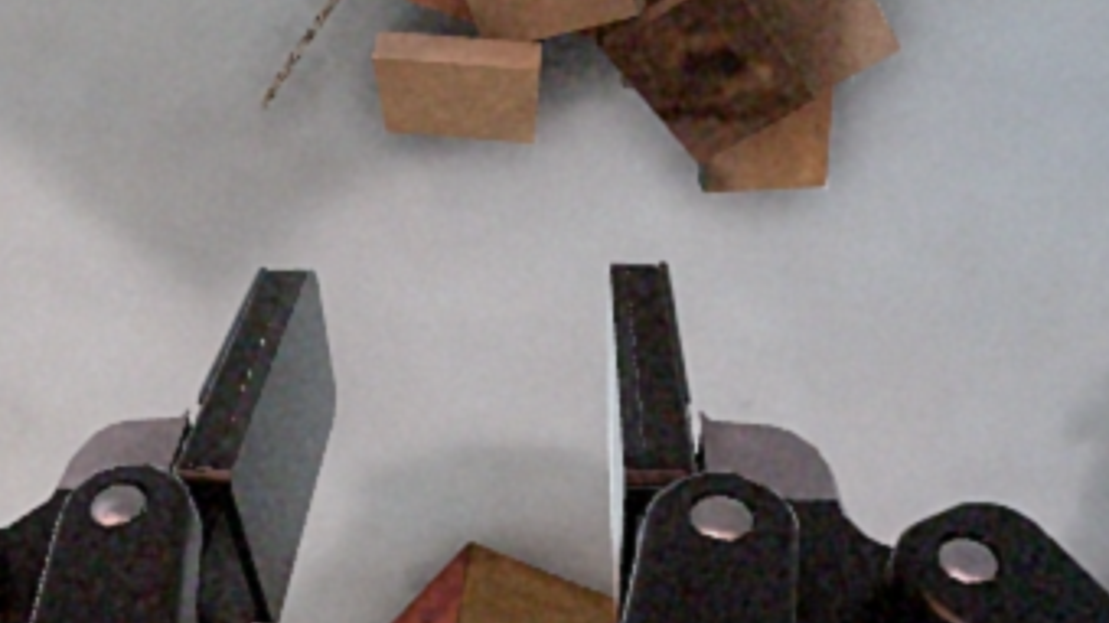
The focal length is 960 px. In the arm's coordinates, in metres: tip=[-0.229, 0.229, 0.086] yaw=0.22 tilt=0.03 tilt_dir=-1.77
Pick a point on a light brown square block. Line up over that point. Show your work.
Light brown square block: at (441, 83)
Where the gripper would land: (502, 118)
Gap right in the image ≈ -0.010 m
Gap up in the image ≈ 0.009 m
Image right, in the arm's axes = (cos(yaw), sin(yaw)) = (cos(0.22), sin(0.22)) = (0.976, 0.218)
Image up, in the arm's axes = (-sin(yaw), cos(yaw)) = (-0.218, 0.976)
Move = gap right · image right + gap up · image up = -0.010 · (0.976, 0.218) + 0.009 · (-0.218, 0.976) = (-0.012, 0.007) m
Goal = tip + move = (-0.229, 0.229) + (-0.012, 0.007) = (-0.241, 0.236) m
Length of the move = √((-0.012)² + 0.007²) = 0.014 m
Lined up to begin with (within 0.02 m)? 0.014 < 0.02, so yes
